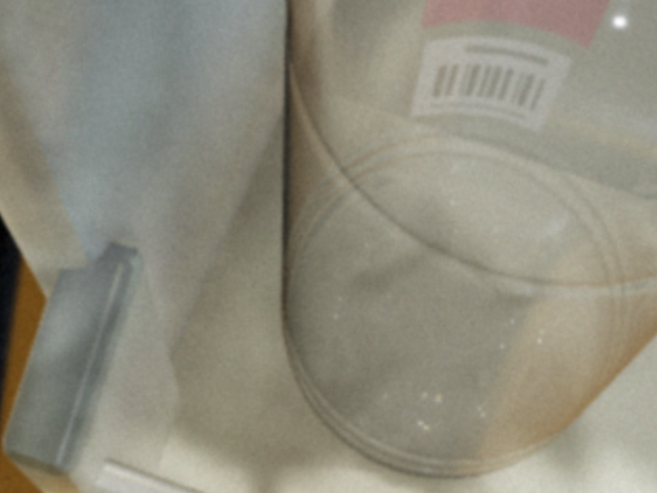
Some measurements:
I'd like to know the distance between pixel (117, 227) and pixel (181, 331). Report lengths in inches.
3.5 inches.

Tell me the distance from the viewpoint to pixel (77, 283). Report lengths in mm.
198 millimetres.

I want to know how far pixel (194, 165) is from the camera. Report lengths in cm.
23.7 centimetres.

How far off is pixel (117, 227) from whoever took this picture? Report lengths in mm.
200 millimetres.

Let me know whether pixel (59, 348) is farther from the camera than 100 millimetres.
Yes.

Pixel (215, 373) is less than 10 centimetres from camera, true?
No.

